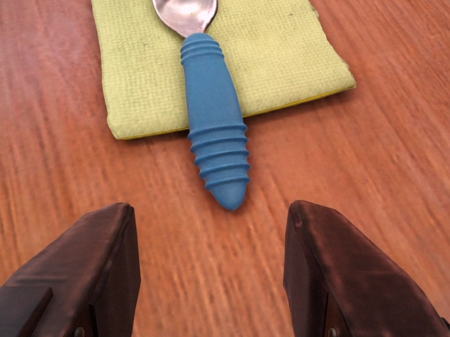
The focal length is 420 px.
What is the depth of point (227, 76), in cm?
17.6
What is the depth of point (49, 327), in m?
0.062
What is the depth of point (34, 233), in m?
0.167
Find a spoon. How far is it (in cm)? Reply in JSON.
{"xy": [224, 168], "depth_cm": 16.0}
